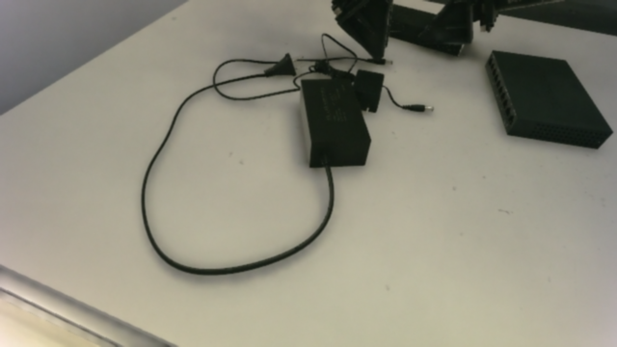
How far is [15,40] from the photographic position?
1.366ft

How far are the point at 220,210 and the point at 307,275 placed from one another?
0.10m

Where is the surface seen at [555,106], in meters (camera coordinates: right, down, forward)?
(0.287, -0.078, 0.387)

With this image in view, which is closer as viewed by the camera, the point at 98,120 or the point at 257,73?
the point at 98,120

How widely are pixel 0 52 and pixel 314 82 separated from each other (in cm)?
38.4

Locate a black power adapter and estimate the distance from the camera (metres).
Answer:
(324,108), 0.344 metres

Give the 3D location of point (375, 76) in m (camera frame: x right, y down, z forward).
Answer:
(0.082, -0.119, 0.409)

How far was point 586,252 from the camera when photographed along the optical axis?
0.940 ft

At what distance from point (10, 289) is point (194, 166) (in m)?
0.17

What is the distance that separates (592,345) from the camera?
23.5 cm

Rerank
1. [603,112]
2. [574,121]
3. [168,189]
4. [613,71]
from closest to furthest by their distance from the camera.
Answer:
1. [168,189]
2. [574,121]
3. [603,112]
4. [613,71]

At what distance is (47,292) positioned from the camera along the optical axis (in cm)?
25.8

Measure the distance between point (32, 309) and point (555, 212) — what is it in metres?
0.46

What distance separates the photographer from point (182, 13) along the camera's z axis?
562 mm

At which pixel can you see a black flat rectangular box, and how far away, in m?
(537, 97), 0.397 m

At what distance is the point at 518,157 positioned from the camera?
1.191 ft

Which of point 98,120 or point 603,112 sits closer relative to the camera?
point 98,120

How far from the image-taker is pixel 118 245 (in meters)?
0.27

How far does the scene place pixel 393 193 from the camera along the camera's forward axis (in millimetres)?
320
